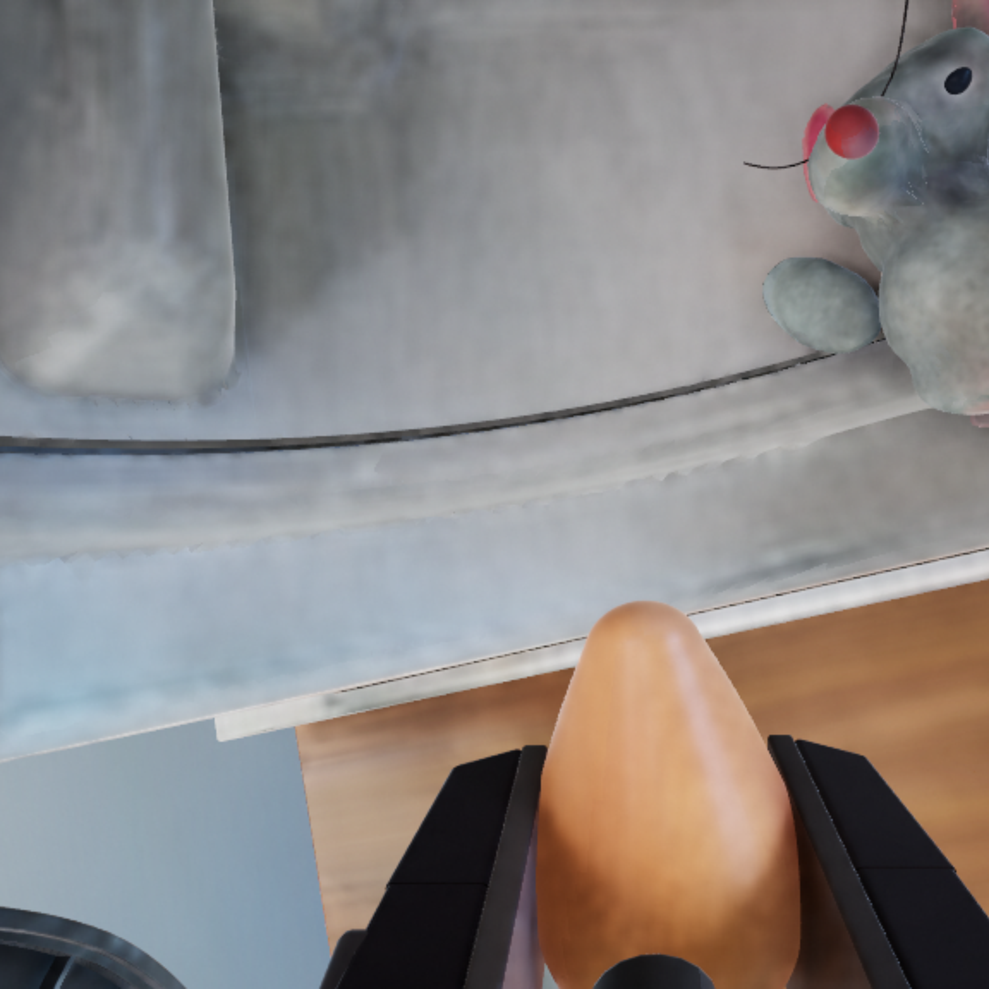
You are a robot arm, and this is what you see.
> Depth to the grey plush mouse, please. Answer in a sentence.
The grey plush mouse appears at a camera distance of 12.6 cm.
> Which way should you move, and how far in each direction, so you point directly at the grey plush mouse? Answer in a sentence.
The sideways and vertical offset from the gripper's axis to the grey plush mouse is 4.6 cm right and 6.6 cm up.
